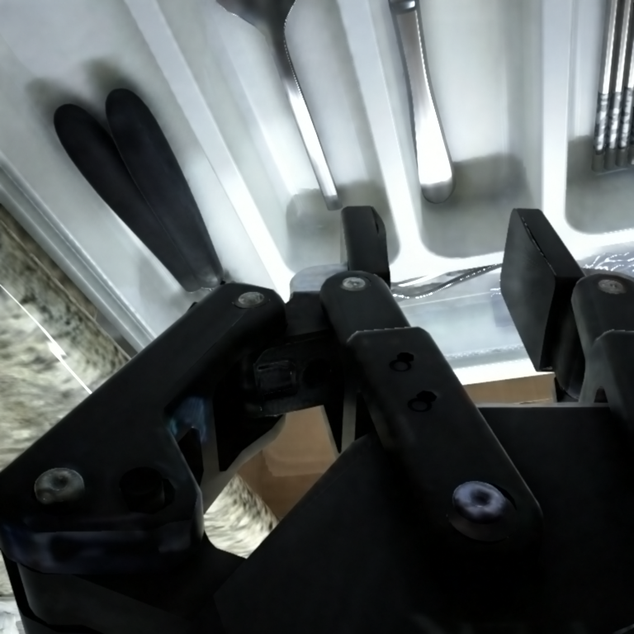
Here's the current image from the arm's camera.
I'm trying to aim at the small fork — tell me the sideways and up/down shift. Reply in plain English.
Move 0.046 metres to the right and 0.123 metres down.
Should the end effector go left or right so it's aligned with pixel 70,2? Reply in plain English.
Should be left.
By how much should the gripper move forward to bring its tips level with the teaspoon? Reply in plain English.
Roughly 0.134 metres.
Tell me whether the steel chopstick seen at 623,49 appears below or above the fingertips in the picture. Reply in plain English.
In the picture, the steel chopstick seen at 623,49 is above the fingertips.
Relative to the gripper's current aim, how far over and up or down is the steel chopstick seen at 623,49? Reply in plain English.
Jog 0.093 metres to the right and 0.018 metres up.
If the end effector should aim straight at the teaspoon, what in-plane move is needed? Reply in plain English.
Roughly 0.045 metres to the left and 0.031 metres up.
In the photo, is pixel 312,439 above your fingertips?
No.
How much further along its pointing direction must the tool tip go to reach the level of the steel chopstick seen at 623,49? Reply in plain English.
Roughly 0.142 metres ahead of the tips.
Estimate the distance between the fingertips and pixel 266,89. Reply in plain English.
I estimate 0.162 metres.
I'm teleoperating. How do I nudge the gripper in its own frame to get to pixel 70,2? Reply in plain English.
In the gripper's own frame, the offset from the fingertips to pixel 70,2 is 0.121 metres to the left, 0.036 metres up and 0.136 metres forward.
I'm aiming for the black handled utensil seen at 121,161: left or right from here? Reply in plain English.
Left for the black handled utensil seen at 121,161.
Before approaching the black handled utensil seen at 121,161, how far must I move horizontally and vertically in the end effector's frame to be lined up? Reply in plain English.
The sideways and vertical offset from the gripper's axis to the black handled utensil seen at 121,161 is 0.115 metres to the left and 0.032 metres down.
